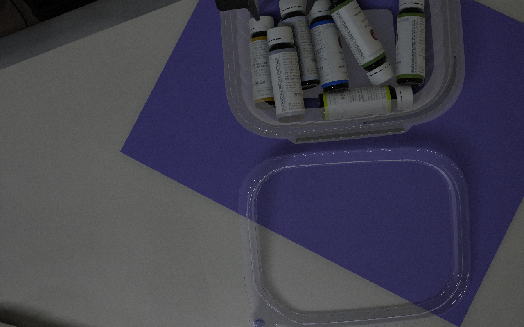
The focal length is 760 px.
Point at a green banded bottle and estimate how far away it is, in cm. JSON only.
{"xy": [412, 23], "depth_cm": 63.9}
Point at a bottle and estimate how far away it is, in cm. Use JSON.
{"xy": [289, 86], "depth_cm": 62.4}
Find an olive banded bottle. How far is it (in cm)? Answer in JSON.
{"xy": [359, 31], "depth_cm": 63.2}
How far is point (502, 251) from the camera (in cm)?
64.6
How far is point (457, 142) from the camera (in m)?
0.66
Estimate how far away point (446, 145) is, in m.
0.66
